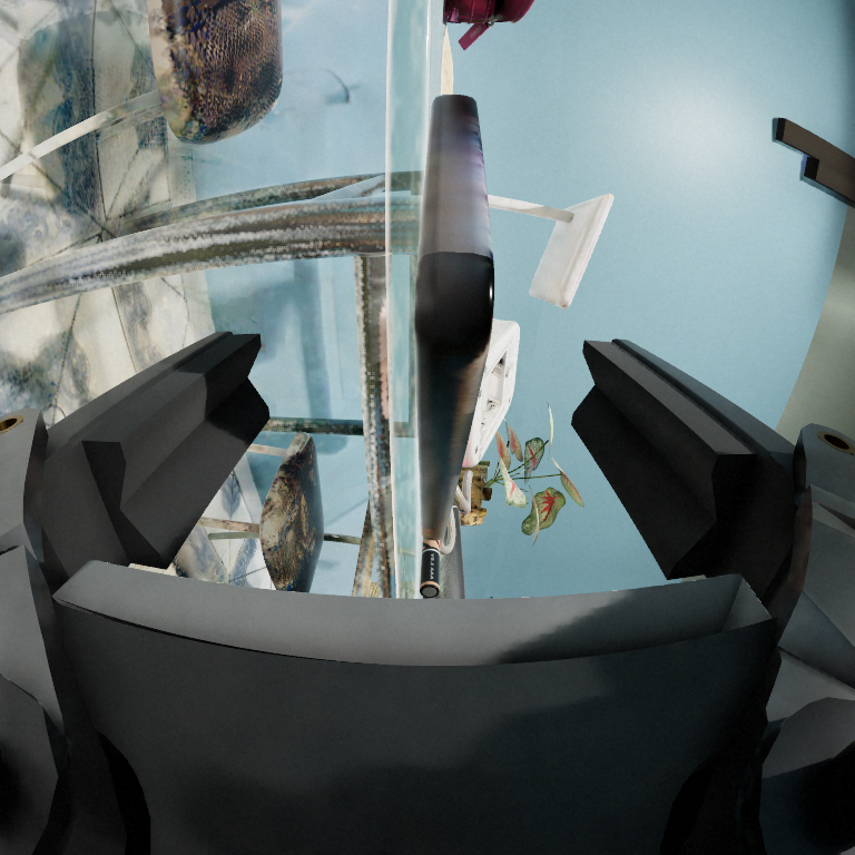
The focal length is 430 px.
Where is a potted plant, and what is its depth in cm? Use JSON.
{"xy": [550, 504], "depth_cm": 81.9}
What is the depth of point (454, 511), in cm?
44.5
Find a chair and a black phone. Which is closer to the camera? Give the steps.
Chair: at (283, 523), depth ~ 87.9 cm
Black phone: at (439, 313), depth ~ 5.5 cm
Depths: 5.5 < 87.9
Closer to the camera: black phone
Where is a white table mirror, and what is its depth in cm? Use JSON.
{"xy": [587, 222], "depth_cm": 49.1}
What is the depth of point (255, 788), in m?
0.01
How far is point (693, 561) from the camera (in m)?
0.05
